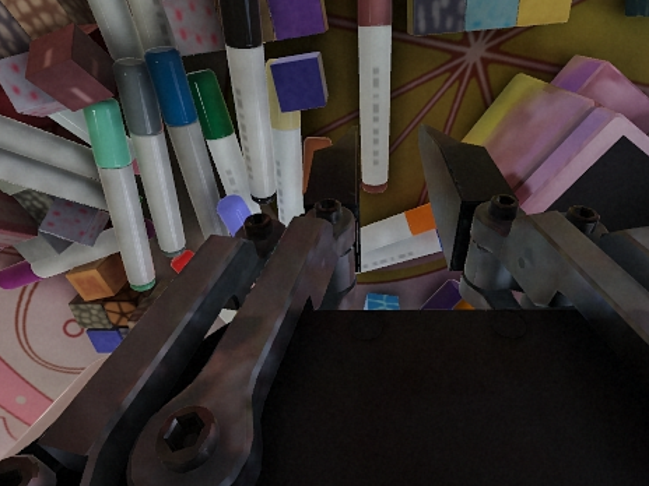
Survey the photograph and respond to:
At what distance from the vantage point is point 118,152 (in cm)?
17.3

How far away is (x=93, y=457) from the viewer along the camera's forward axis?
0.117 feet

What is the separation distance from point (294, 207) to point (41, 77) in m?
0.110

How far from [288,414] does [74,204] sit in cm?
20.3

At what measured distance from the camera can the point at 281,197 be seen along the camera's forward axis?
0.191m

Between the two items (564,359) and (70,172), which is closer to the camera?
(564,359)

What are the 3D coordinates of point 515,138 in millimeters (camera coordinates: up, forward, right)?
(41, 138, 75)

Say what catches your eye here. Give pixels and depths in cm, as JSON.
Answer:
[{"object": "black capped marker", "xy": [245, 30], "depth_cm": 13.3}, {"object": "mint capped marker", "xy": [134, 256], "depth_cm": 20.3}, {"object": "reddish brown capped marker", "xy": [376, 169], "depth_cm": 17.8}, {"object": "grey capped marker", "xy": [150, 148], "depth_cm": 17.2}]

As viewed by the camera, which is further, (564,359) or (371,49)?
(371,49)

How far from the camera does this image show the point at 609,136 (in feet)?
0.342

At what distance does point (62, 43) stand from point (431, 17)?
13.8 cm

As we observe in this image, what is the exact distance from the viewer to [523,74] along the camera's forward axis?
15.8cm

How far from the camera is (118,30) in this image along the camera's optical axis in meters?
0.155

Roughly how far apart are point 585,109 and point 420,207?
3.65 inches

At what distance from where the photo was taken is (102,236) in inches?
8.45

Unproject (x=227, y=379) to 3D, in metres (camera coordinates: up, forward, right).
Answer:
(-0.014, 0.040, -0.010)

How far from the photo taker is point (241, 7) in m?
0.128

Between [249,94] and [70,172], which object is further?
[70,172]
